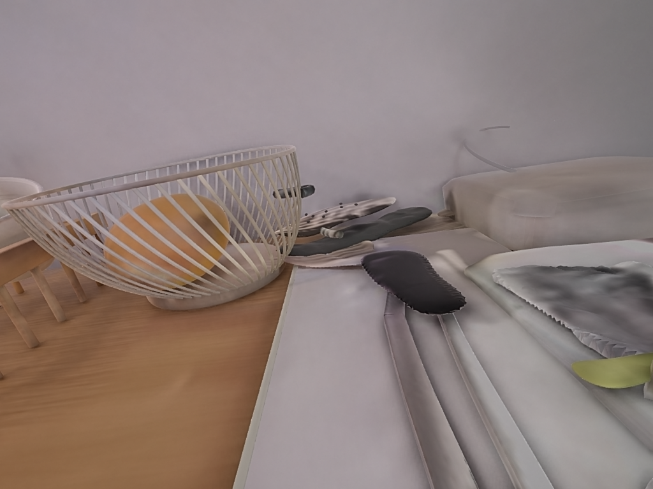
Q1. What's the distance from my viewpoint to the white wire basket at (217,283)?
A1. 270 mm

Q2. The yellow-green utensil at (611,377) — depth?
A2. 104 mm

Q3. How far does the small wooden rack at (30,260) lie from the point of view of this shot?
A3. 241 mm

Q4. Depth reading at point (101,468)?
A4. 130 mm

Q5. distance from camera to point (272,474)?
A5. 106 mm

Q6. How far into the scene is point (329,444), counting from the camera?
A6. 114 mm

